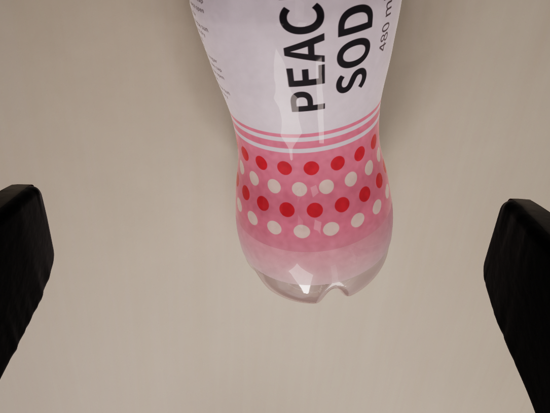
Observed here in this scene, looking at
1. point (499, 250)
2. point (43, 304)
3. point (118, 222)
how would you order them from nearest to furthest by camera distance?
point (499, 250)
point (118, 222)
point (43, 304)

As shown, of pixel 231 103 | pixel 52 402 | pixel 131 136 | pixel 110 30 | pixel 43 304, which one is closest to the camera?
pixel 231 103

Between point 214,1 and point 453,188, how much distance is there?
188mm

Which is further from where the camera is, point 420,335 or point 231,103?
point 420,335

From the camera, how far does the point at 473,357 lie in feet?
1.342

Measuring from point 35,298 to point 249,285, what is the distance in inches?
8.32

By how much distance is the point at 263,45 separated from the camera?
182mm

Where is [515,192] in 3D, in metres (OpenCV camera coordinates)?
(0.137, -0.008, 0.329)

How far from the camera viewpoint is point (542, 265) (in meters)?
0.107

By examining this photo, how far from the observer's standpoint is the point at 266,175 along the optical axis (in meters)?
0.225

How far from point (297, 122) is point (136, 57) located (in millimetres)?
86

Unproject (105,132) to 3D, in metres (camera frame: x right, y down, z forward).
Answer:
(-0.076, -0.033, 0.264)

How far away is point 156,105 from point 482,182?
18.1cm

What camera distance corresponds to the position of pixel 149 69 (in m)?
0.251

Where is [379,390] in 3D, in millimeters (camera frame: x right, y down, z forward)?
(73, 129, 411)

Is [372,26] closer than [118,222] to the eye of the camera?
Yes

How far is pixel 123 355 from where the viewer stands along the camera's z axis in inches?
13.57

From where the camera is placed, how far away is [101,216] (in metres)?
0.288

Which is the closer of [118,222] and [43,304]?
[118,222]

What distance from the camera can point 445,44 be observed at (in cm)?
26.9

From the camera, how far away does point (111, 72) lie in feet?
0.815

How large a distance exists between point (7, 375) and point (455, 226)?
0.269m
